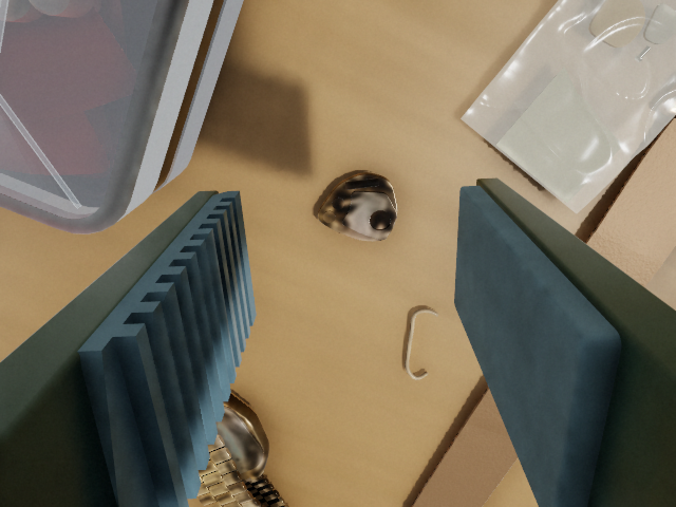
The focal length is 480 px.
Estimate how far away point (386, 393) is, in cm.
15.9
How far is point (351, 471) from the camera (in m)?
0.173
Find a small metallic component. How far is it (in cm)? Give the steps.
Location: (369, 218)
Opposite edges: (332, 190), (395, 221)
Size in the image = √((395 − 332)² + (221 − 190)²) = 70 px
Actual size ≈ 1.9 cm
Distance from the camera = focal length × actual size / size in the image = 480 × 1.9 / 70 = 13.0 cm
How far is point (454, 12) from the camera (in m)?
0.115
